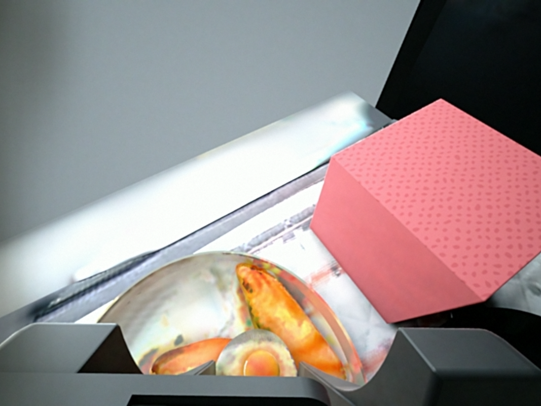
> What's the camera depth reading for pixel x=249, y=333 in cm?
14.5
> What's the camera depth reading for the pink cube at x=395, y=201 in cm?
13.2
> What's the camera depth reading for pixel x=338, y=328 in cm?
16.4
